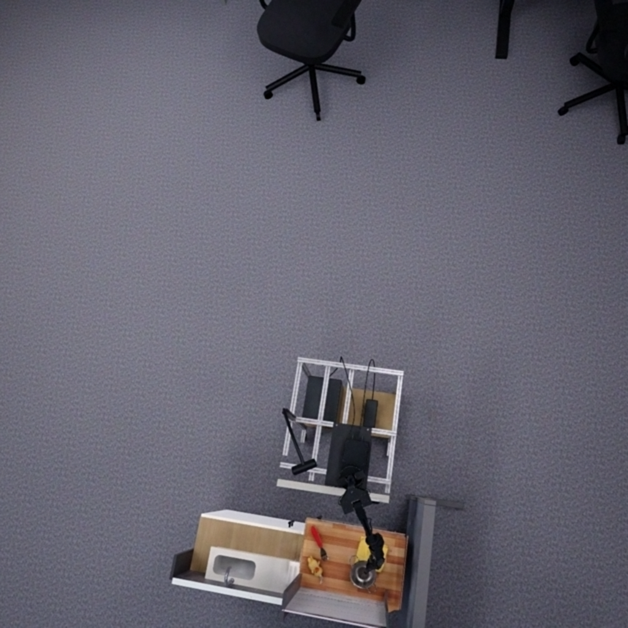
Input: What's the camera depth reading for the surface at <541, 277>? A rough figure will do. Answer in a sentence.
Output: From the lens, the surface at <541, 277> is about 3.1 m away.
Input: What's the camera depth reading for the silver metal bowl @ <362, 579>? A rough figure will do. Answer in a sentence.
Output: From the lens, the silver metal bowl @ <362, 579> is about 2.2 m away.
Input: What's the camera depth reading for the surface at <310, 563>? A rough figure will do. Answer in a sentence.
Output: From the lens, the surface at <310, 563> is about 2.2 m away.
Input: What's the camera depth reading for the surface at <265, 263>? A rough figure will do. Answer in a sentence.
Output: From the lens, the surface at <265, 263> is about 3.3 m away.
